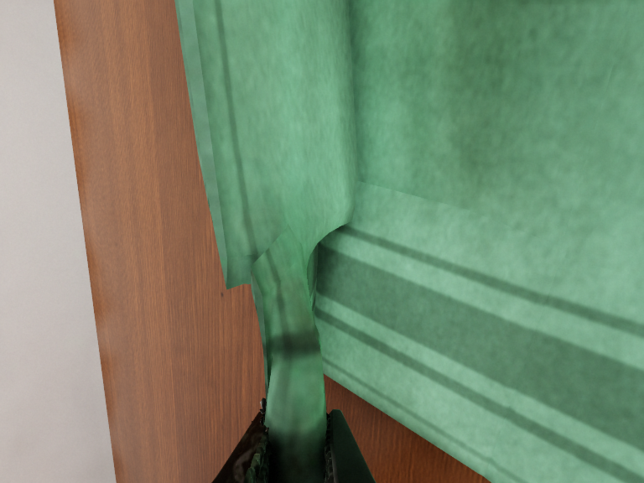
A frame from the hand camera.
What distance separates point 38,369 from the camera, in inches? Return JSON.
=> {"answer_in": 13.8}
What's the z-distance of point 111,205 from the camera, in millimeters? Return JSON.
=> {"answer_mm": 298}
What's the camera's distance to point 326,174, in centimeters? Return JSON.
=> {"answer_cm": 11.3}
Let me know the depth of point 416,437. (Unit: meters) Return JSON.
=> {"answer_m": 0.145}
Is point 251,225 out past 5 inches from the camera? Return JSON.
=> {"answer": false}
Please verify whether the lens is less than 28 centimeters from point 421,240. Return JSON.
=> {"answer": true}
